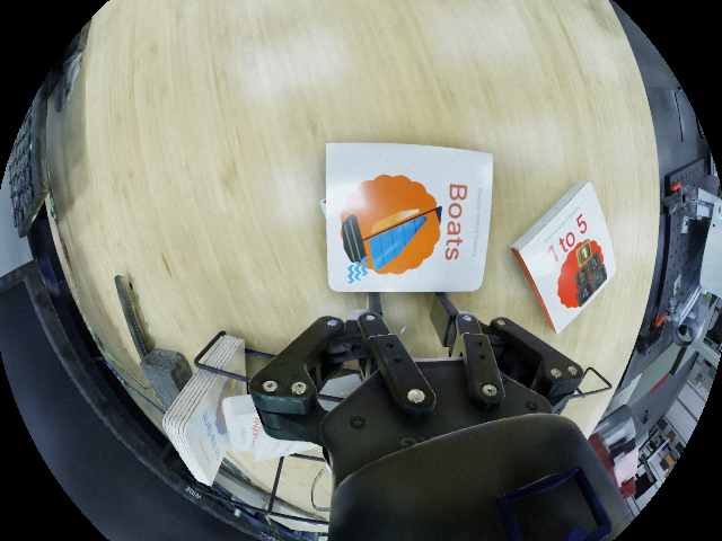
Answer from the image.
How far do the arm's fingertips sit from the spot at column 223, row 107? A rough figure will do.
approximately 0.19 m
State whether the spot at column 481, row 142 appears left or right of the gripper.
right
What's the sideways correction so the jaws line up with the spot at column 628, row 273? A rough figure will do.
right 0.26 m
What up/down adjustment of the end effector, in its own frame, centers it on the spot at column 628, row 273? A rough figure will do.
up 0.02 m
